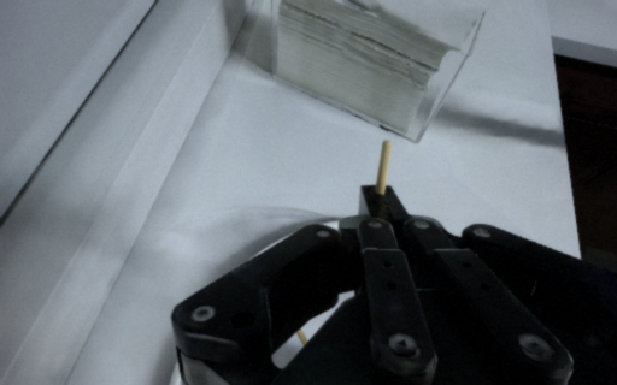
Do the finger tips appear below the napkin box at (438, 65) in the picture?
yes
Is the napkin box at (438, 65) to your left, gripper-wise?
no
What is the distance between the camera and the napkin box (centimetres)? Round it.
44 cm
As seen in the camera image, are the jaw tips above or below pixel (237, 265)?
above
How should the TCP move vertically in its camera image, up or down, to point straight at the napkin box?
up
